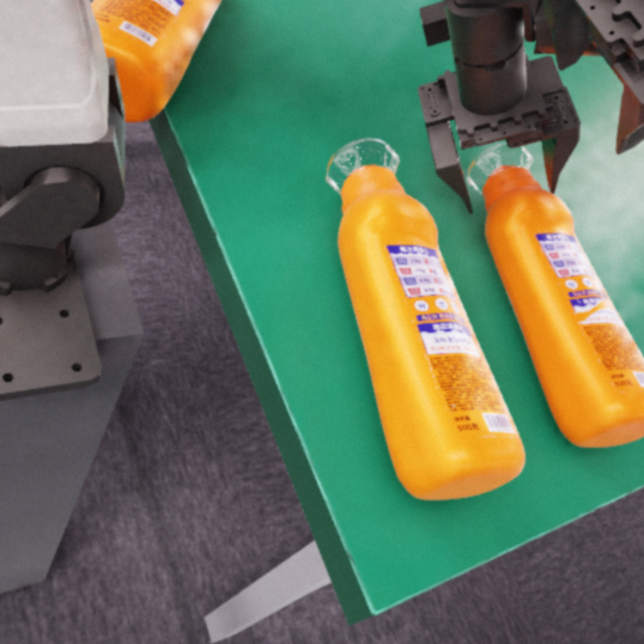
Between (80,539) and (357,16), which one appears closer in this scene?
(357,16)

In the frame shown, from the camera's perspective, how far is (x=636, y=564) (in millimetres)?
1508

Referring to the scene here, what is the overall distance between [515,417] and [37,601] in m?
0.802

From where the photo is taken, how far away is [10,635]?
96.4 centimetres

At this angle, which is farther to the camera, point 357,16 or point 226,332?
point 226,332

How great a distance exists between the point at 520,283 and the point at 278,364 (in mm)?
237

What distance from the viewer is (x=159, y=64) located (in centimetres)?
51.1

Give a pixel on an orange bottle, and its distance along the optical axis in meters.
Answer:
(425,430), 0.437 meters

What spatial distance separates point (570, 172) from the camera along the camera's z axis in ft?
2.643

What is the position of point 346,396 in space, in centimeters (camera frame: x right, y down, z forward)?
(1.8, 5.5, 49.8)

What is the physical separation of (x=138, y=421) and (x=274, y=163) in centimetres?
74.4

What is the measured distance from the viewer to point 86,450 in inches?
24.06

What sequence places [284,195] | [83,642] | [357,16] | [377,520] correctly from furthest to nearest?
1. [83,642]
2. [357,16]
3. [284,195]
4. [377,520]

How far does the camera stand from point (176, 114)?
583mm

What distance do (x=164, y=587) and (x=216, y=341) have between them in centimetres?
47.7

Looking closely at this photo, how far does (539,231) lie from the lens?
1.977ft

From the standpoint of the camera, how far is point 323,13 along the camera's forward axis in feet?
2.536

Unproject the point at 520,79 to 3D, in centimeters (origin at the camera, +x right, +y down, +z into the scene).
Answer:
(16.4, -20.1, 55.7)
